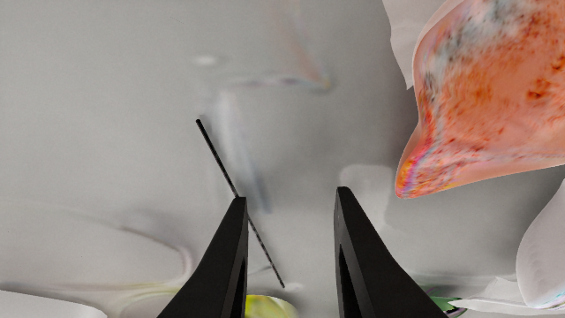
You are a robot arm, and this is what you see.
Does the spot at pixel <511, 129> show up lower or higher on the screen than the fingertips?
higher
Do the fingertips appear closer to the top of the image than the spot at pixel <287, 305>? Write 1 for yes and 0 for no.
1
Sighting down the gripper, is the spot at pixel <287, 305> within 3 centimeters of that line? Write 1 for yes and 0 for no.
0
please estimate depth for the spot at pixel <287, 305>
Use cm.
19
